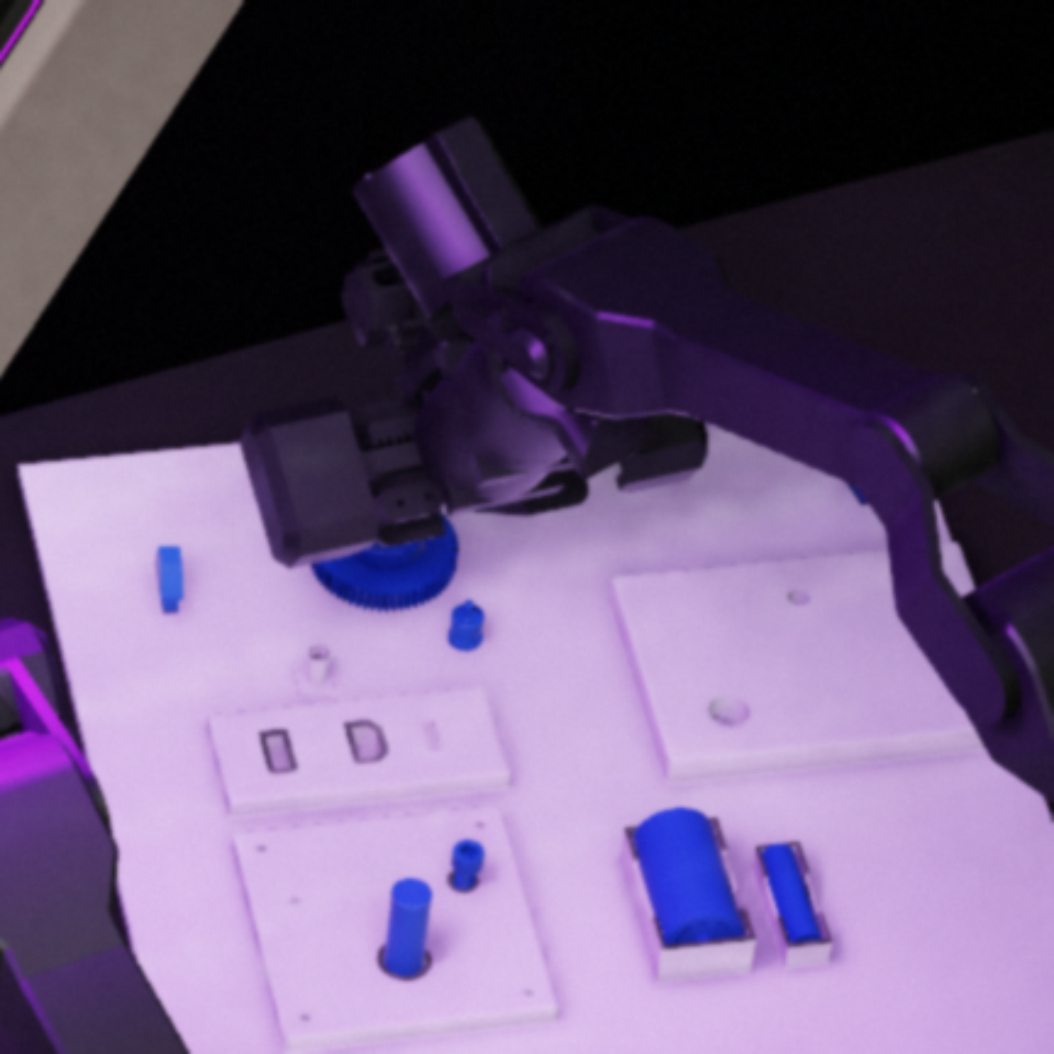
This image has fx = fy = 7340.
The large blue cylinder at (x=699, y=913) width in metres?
Approximately 0.03m

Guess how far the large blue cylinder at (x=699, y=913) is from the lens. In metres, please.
Approximately 2.90m

